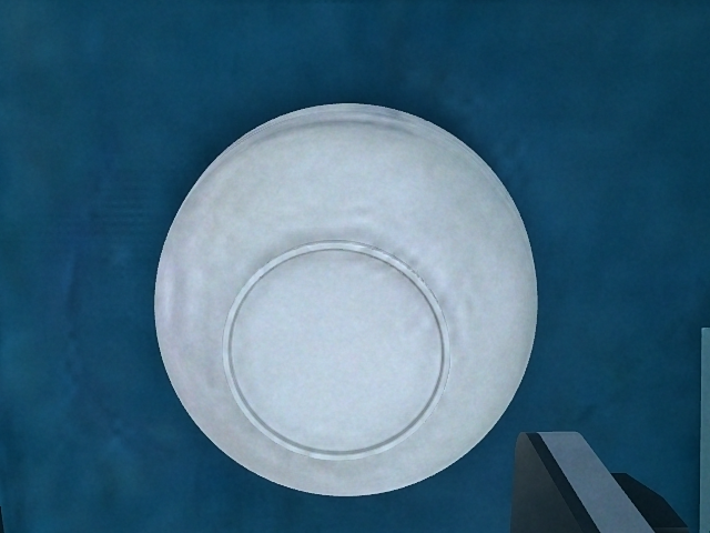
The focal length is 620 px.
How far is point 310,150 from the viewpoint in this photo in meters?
0.149

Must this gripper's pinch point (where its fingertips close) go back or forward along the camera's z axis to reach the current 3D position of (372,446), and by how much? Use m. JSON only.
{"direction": "forward", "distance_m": 0.065}

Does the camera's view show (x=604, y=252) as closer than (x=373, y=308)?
No

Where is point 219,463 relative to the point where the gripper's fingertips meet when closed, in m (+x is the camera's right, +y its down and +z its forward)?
(-0.033, 0.037, 0.130)

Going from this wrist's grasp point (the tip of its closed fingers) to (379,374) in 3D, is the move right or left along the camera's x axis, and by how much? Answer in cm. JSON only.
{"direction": "right", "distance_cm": 1.9}

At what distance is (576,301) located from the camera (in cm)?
19.6

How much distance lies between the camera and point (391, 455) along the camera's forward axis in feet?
0.492

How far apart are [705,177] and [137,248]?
6.97 inches

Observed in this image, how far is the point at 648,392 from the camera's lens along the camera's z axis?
20.1cm

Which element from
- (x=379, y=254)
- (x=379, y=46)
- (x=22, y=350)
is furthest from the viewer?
(x=22, y=350)

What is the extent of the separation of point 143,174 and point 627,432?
0.177 meters

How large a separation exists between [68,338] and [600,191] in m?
0.177

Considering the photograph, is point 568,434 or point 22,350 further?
point 22,350

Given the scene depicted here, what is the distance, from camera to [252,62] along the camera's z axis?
7.28 inches

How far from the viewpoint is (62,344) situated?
20.6 centimetres

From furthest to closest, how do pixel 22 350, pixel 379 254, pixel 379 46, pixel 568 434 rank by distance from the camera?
pixel 22 350 > pixel 379 46 > pixel 379 254 > pixel 568 434

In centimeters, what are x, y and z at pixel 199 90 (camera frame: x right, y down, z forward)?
(-4.7, -5.3, 18.7)

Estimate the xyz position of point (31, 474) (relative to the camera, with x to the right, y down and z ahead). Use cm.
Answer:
(-11.3, 7.3, 21.6)

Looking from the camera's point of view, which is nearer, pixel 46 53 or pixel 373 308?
pixel 373 308

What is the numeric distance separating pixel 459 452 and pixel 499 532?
0.236 feet

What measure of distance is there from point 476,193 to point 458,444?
0.207 feet

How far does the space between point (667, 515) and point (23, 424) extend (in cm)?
20.9

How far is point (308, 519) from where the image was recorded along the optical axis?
21.5cm

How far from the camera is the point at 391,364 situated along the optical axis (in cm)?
14.3

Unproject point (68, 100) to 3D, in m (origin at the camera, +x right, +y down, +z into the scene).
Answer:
(-0.088, -0.051, 0.189)

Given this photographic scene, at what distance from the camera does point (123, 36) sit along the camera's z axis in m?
0.185

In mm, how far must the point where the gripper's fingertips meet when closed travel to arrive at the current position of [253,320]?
63
